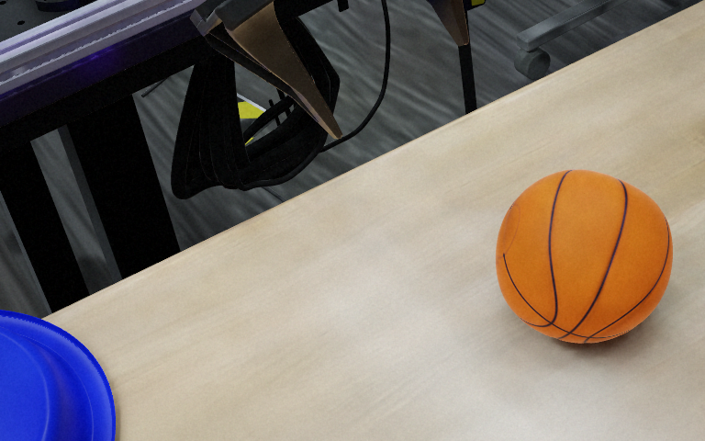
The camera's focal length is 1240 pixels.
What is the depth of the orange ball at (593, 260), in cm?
60.2
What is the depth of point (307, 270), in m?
0.708
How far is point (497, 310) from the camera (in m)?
0.664
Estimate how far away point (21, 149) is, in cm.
174.9
